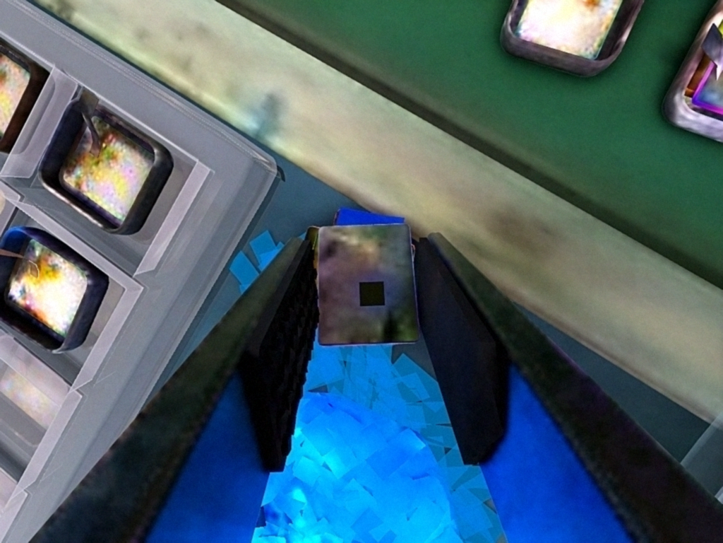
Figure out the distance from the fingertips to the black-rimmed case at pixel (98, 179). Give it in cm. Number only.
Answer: 12
